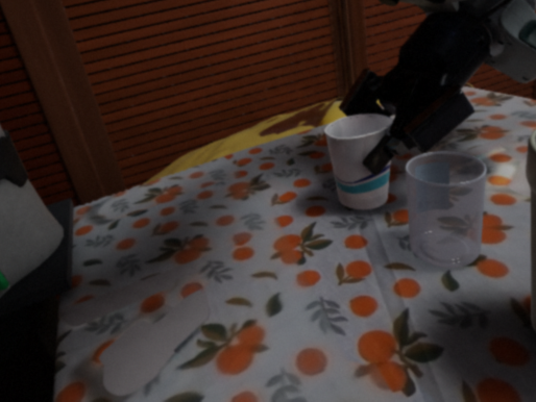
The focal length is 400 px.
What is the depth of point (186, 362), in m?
0.296
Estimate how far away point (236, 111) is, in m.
1.095
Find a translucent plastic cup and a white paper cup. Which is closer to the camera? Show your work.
Translucent plastic cup: pixel (449, 232), depth ≈ 31.2 cm
White paper cup: pixel (357, 142), depth ≈ 39.1 cm
Compare the depths: 31.2 < 39.1
Answer: translucent plastic cup
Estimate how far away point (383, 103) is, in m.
0.430
